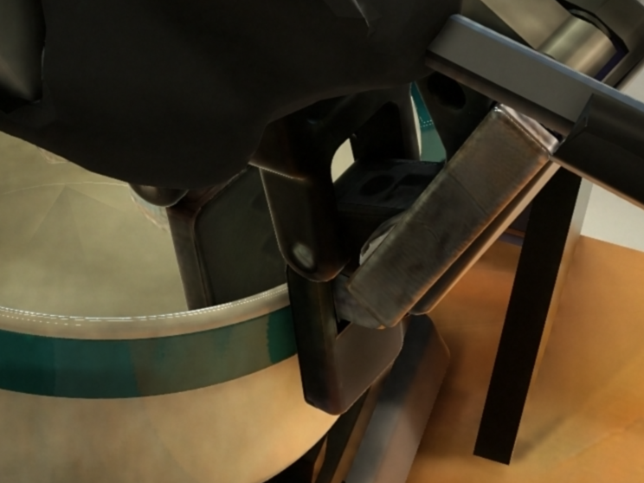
[request] Has the surface at <136, 446> got more than 43 cm of space between it and the camera? (Y/N)
[reply] N
[request] Has the surface at <260, 169> got more than 20 cm of space between it and the camera? (Y/N)
[reply] Y
[request] Has the surface at <259, 16> got more than 24 cm of space between it and the camera? (Y/N)
[reply] N
[request] Has the surface at <466, 460> got more than 80 cm of space between it and the camera? (Y/N)
[reply] N
[request] Has the surface at <254, 150> got more than 7 cm of space between it and the camera? (Y/N)
[reply] Y
